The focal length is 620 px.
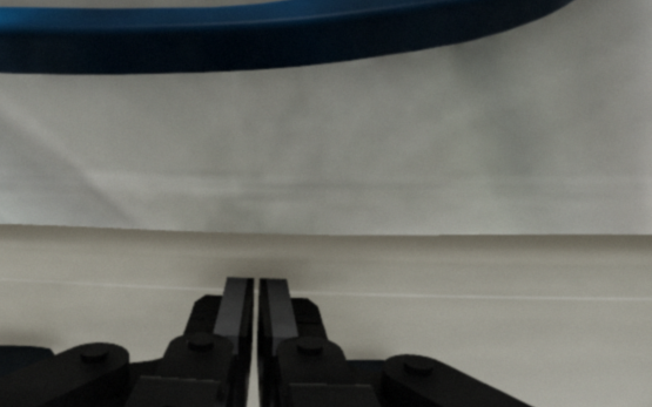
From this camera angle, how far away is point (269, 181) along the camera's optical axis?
121 millimetres

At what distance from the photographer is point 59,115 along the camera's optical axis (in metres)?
0.10

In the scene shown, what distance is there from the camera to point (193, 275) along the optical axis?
0.15m

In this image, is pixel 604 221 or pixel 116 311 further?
pixel 116 311

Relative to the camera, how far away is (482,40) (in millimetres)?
95

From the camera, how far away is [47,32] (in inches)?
2.30

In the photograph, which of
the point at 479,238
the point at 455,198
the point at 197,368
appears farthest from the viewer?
the point at 479,238

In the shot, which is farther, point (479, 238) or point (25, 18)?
point (479, 238)

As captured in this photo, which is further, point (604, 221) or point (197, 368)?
point (604, 221)

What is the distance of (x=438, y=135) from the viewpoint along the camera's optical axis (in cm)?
11.3

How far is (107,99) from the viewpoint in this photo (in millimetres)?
99

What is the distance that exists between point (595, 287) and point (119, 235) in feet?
0.39

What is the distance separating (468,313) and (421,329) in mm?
15

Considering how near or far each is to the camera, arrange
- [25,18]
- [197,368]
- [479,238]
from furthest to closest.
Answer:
1. [479,238]
2. [197,368]
3. [25,18]

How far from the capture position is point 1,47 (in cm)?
5.9

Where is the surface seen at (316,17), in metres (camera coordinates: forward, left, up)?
(0.063, 0.001, 0.018)

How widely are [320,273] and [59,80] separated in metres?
0.08

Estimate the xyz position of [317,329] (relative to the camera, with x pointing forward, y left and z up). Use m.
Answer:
(0.134, 0.002, -0.027)

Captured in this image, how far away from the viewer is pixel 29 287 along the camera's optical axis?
15.9 cm

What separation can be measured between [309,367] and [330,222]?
37 millimetres

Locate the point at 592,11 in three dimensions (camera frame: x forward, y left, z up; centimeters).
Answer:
(9.2, -3.6, 2.6)

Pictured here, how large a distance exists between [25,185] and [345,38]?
82 mm

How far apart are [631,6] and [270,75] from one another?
50 mm
